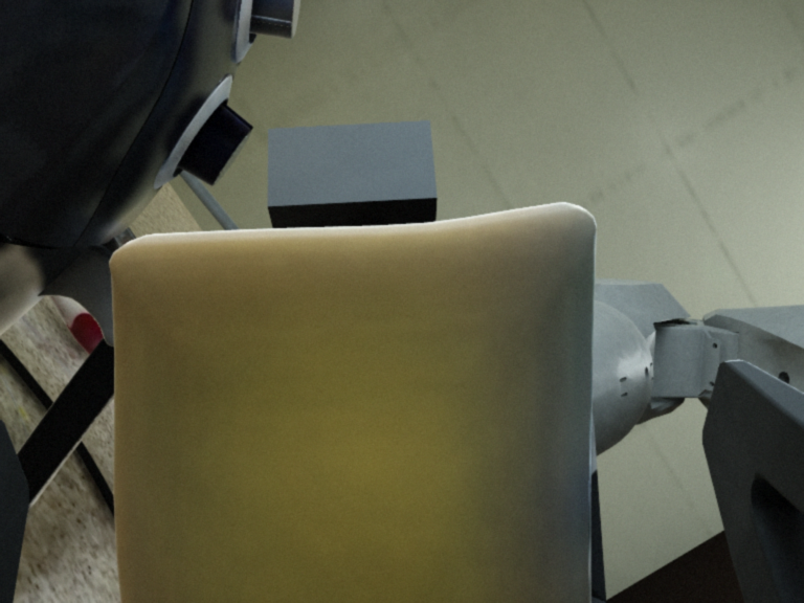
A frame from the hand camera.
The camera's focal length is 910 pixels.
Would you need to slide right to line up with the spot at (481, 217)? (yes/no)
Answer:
yes
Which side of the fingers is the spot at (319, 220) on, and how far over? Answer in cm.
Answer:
left: 1 cm
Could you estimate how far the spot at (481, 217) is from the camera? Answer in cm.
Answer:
roughly 13 cm
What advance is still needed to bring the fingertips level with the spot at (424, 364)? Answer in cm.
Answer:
roughly 1 cm
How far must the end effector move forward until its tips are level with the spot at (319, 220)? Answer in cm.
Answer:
roughly 11 cm
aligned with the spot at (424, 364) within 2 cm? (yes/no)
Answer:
yes
